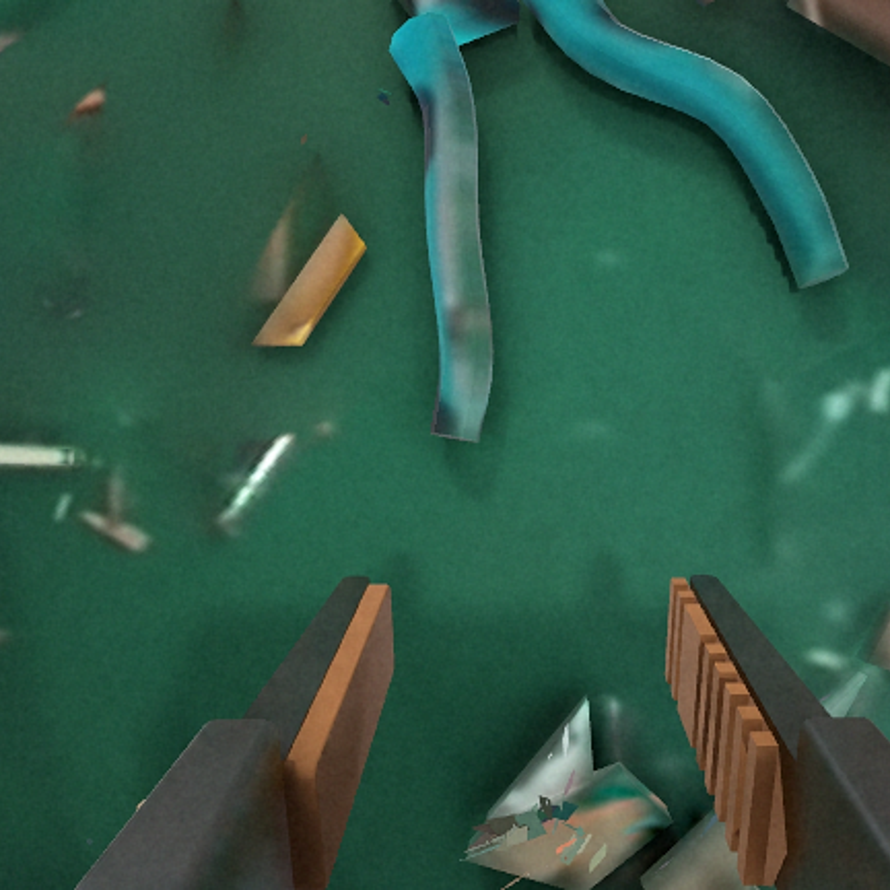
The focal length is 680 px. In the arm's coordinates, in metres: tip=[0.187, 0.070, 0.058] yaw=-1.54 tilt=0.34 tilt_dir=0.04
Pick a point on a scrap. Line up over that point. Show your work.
Scrap: pixel (561, 759)
Going straight down, the gripper lands at: (525, 579)
Error right in the image ≈ 0.008 m
Error up in the image ≈ -0.040 m
Image right, in the arm's axes = (cos(yaw), sin(yaw)) = (cos(-1.54), sin(-1.54)) = (0.031, -1.000)
Image up, in the arm's axes = (-sin(yaw), cos(yaw)) = (1.000, 0.031)
Move = error right × image right + error up × image up = 0.008 × (0.031, -1.000) + (-0.040) × (1.000, 0.031) = (-0.040, -0.009) m
Goal = tip + move = (0.187, 0.070) + (-0.040, -0.009) = (0.147, 0.061) m
Distance to move = √((-0.040)² + (-0.009)²) = 0.041 m
Already lined up (within 0.02 m)? 0.041 ≥ 0.02, so no
